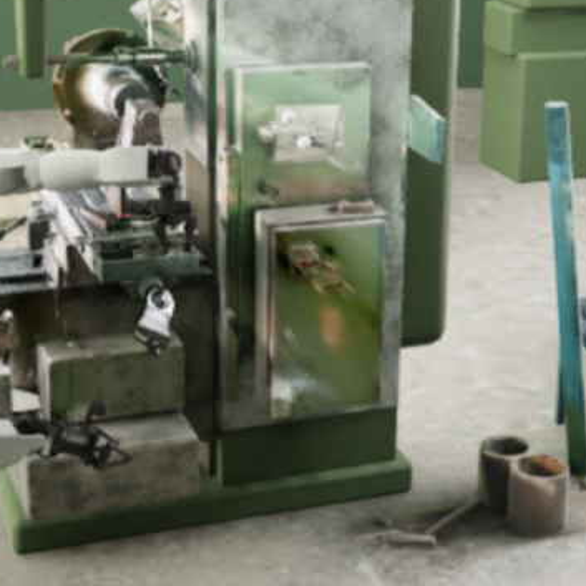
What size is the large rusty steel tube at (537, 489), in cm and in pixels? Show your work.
Physical size ~ 24.6 cm
Endpoints: (535, 534), (540, 453)
Apparent size = sqrt((540 - 535)**2 + (534 - 453)**2) = 81 px
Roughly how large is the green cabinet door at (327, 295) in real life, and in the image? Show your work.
Physical size ~ 55.2 cm
Endpoints: (326, 411), (329, 224)
Apparent size = sqrt((329 - 326)**2 + (411 - 224)**2) = 187 px
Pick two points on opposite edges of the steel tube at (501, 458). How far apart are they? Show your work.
Physical size ~ 21.2 cm
Endpoints: (483, 497), (513, 436)
Apparent size = sqrt((513 - 483)**2 + (497 - 436)**2) = 68 px
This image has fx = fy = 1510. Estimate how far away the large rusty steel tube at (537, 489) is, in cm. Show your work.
Depth = focal length * physical size / apparent size = 1510 * 24.6 / 81 = 458.6 cm
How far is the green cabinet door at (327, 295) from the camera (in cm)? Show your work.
Depth = focal length * physical size / apparent size = 1510 * 55.2 / 187 = 445.7 cm
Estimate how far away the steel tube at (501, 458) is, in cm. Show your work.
Depth = focal length * physical size / apparent size = 1510 * 21.2 / 68 = 470.8 cm
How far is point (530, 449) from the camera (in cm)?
465.9
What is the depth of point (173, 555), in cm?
428.3
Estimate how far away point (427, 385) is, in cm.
552.9
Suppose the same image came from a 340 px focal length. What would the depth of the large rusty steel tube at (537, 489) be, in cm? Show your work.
Depth = focal length * physical size / apparent size = 340 * 24.6 / 81 = 103.3 cm
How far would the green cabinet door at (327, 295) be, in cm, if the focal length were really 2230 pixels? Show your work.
Depth = focal length * physical size / apparent size = 2230 * 55.2 / 187 = 658.3 cm
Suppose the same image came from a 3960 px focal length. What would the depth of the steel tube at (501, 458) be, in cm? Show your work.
Depth = focal length * physical size / apparent size = 3960 * 21.2 / 68 = 1234.6 cm
